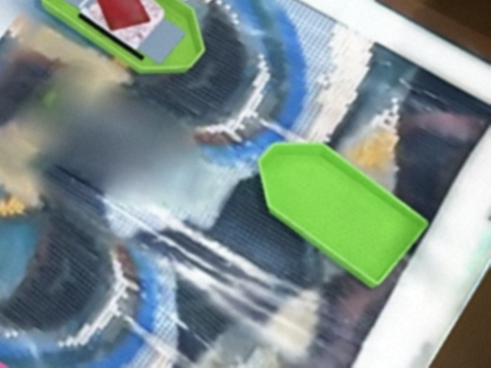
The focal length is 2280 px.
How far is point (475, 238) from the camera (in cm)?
121.0
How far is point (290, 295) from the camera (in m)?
1.184
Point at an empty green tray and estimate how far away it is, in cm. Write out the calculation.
Location: (295, 171)
Endpoints: (263, 152), (402, 256)
Span in the image = √((402 − 263)² + (256 − 152)²) = 174 px
Real span ≈ 9.0 cm
Depth = focal length × real span / span in the image = 2280 × 9.0 / 174 = 117.9 cm
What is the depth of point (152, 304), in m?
1.176
